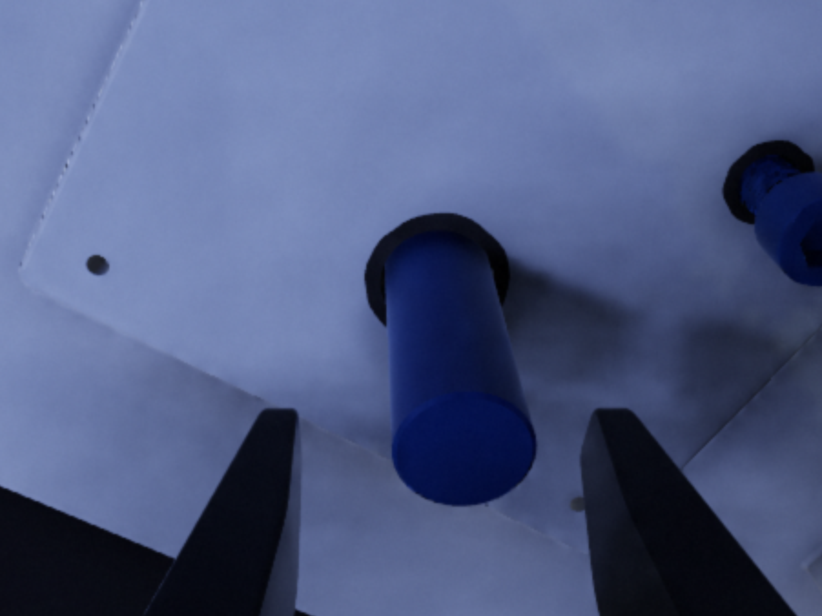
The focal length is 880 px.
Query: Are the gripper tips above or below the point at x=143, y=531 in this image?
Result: above
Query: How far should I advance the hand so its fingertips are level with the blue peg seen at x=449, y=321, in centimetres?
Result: 1.1
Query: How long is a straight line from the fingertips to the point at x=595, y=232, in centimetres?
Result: 4.4
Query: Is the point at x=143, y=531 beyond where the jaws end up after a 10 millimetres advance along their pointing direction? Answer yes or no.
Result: yes
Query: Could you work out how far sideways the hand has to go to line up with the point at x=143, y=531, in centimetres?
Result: left by 5.2
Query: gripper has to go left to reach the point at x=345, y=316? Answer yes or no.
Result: yes
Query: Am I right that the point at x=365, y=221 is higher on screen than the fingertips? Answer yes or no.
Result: yes
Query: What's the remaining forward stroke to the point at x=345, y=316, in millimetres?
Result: 32
